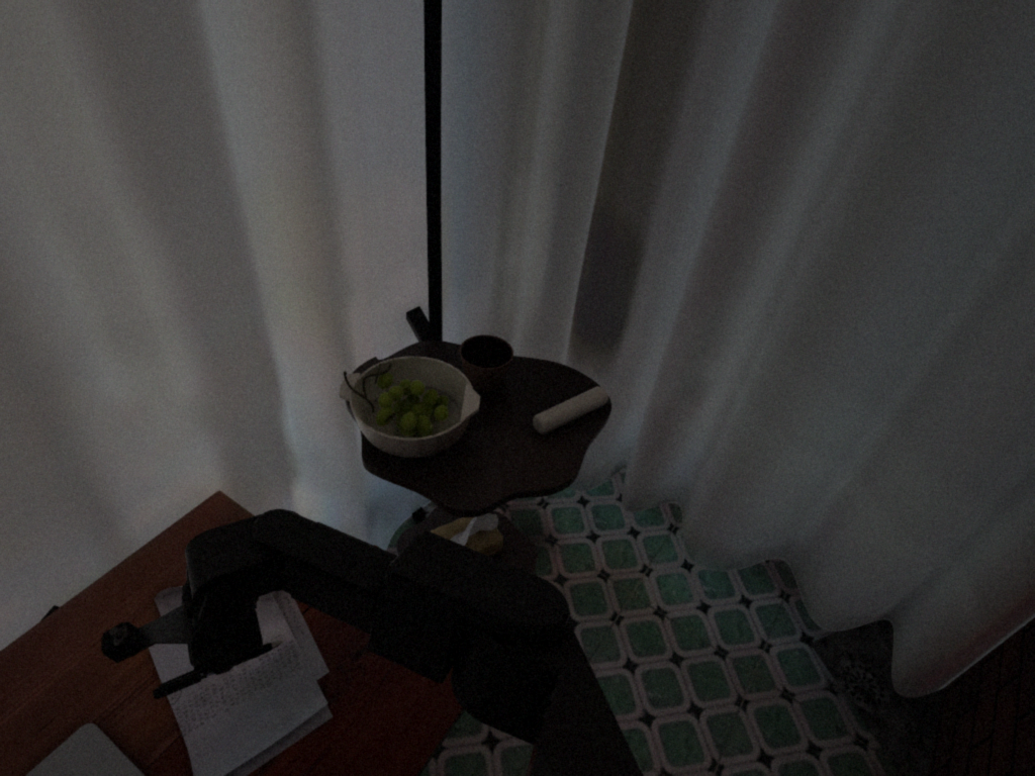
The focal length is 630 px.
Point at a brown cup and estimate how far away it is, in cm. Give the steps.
Position in the image: (486, 366)
Edge pixels: (486, 335), (486, 391)
Size in pixels = 391 - 335 = 56 px
Physical size ≈ 9.1 cm
Distance = focal length × physical size / size in pixels = 630 × 9.1 / 56 = 102.4 cm
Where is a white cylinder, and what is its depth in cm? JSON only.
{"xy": [591, 396], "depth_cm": 96.6}
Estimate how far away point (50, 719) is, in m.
0.713
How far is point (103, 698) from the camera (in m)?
0.735
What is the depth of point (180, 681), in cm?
70.2
